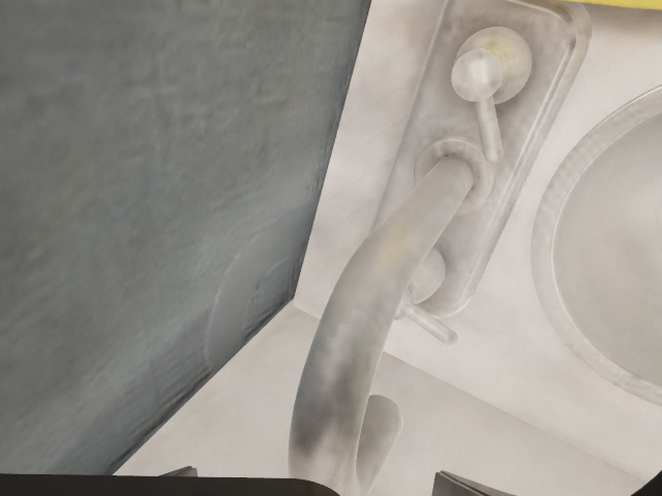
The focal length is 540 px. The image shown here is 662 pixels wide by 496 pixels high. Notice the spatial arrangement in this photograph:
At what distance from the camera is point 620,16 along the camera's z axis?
0.692ft

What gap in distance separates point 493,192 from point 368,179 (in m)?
0.07

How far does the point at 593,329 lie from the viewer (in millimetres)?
271

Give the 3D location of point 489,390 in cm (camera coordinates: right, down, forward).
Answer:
(8.8, 7.9, 29.9)

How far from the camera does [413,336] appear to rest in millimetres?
306

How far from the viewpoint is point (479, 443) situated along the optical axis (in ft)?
0.90

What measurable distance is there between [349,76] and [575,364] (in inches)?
7.26

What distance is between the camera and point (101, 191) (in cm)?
13.9

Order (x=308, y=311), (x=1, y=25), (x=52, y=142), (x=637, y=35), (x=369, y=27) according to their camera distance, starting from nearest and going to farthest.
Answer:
1. (x=1, y=25)
2. (x=52, y=142)
3. (x=637, y=35)
4. (x=369, y=27)
5. (x=308, y=311)

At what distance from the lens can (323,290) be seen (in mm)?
320

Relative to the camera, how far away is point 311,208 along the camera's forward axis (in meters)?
0.30

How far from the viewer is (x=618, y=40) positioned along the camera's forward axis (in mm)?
214

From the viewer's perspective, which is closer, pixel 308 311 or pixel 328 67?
pixel 328 67

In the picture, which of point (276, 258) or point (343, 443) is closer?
point (343, 443)

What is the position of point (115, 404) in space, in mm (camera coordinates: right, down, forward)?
(-77, 56, 191)

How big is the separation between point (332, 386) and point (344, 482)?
29 millimetres

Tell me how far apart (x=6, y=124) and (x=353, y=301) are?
0.09 metres
